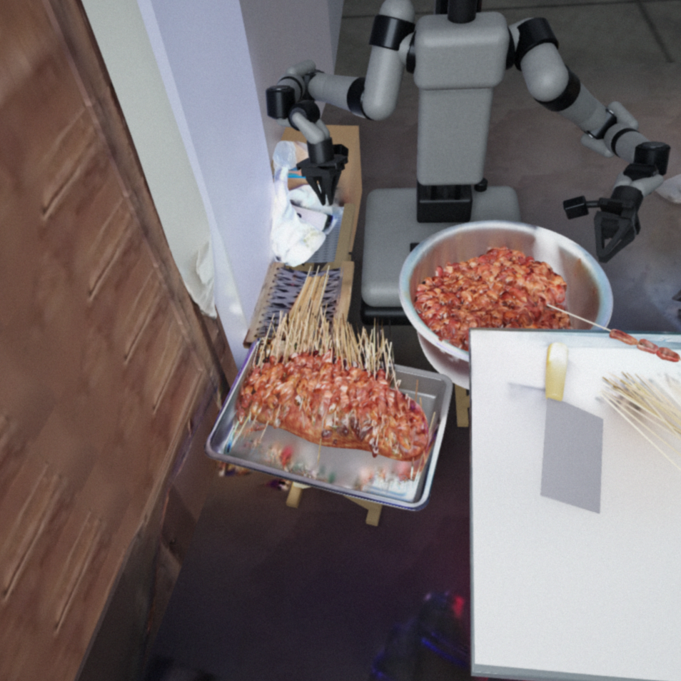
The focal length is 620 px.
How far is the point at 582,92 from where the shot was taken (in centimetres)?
138.1

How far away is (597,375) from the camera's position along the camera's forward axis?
1.125 meters

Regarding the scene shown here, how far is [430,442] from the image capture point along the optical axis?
1.320 m

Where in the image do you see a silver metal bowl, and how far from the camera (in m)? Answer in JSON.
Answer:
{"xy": [587, 300], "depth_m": 1.441}

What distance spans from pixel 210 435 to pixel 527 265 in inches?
33.72

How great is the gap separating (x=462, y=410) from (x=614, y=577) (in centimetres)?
77.4

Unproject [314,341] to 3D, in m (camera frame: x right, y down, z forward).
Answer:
(-0.061, 0.003, 1.456)

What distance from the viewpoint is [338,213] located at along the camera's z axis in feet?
6.171

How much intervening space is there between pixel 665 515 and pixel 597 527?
108mm

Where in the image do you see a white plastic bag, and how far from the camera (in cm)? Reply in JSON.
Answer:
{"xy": [297, 237], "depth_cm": 172.2}

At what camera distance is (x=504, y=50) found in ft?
4.343

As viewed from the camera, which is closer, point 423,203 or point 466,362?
point 466,362

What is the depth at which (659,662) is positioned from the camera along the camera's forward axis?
0.833 metres

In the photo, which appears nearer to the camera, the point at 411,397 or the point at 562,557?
the point at 562,557

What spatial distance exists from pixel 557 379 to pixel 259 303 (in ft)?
2.716

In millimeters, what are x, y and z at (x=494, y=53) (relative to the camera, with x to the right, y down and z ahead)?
(325, -605, 1324)

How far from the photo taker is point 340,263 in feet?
5.714

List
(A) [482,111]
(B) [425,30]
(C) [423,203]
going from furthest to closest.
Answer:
(C) [423,203] > (A) [482,111] > (B) [425,30]

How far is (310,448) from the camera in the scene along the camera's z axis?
4.500 ft
